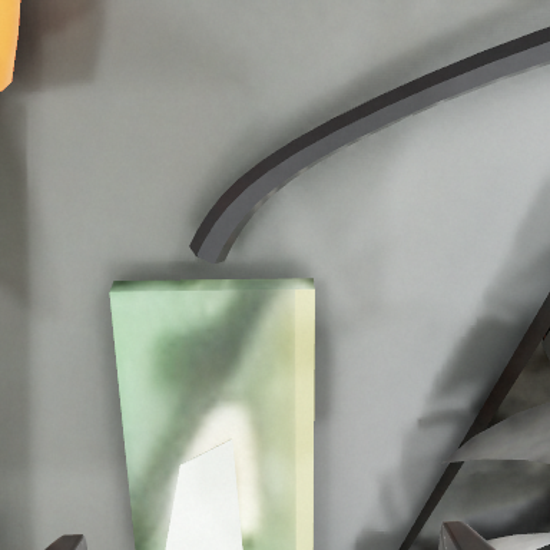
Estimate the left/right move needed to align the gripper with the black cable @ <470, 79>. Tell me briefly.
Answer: About 2.9 cm to the right.
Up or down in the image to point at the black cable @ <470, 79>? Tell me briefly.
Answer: In the picture, up.
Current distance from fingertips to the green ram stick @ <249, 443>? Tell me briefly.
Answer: About 2.8 cm.
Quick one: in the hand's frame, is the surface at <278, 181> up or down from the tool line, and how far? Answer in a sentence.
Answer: That's 4.5 cm up, gripper frame.
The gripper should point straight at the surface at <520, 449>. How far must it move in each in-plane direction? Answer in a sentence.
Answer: Go 4.0 cm to the right and 0.0 cm up.
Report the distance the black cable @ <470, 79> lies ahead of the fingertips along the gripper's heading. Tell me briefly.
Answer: Looks like 2.3 cm.
